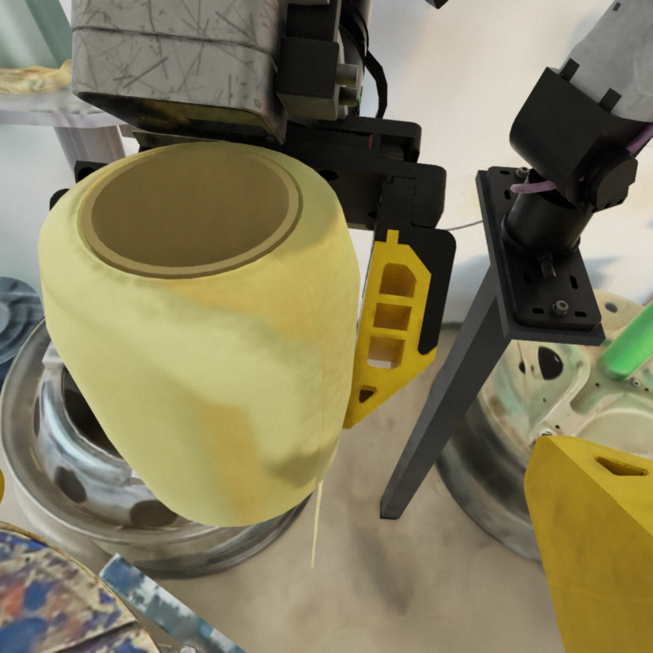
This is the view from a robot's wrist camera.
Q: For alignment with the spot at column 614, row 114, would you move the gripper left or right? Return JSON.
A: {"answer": "right"}
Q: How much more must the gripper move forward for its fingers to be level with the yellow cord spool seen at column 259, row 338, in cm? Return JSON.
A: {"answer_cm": 1.9}
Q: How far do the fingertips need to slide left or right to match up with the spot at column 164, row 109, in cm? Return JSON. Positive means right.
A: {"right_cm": -2.3}
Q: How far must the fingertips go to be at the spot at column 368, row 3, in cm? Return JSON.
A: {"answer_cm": 19.7}
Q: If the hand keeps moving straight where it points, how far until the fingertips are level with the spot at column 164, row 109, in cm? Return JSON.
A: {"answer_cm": 5.6}
